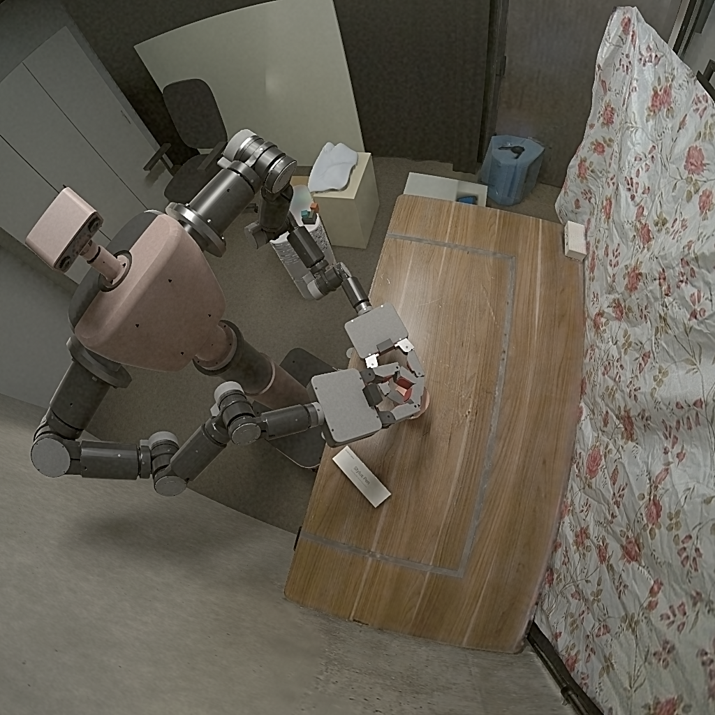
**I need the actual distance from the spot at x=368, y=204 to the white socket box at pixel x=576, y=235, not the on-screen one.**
135.7 centimetres

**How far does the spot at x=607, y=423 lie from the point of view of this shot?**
77.0 centimetres

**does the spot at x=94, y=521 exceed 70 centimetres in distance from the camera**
yes

